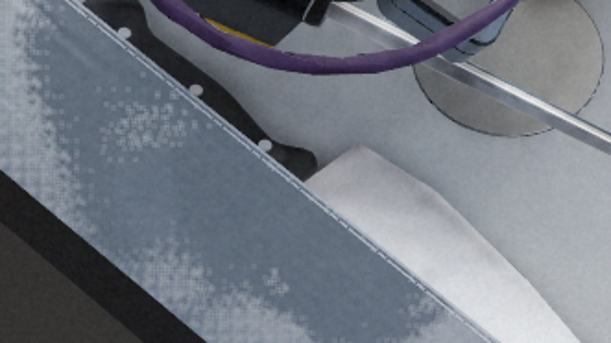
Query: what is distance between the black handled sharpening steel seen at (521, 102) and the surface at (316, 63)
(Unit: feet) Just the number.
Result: 0.7
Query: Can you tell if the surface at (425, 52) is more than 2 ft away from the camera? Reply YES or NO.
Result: YES
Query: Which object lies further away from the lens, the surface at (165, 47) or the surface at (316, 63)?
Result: surface at (165, 47)
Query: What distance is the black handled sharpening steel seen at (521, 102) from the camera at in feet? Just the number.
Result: 4.6
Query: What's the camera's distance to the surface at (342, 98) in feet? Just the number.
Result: 5.0
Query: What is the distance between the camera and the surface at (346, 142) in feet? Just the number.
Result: 5.0
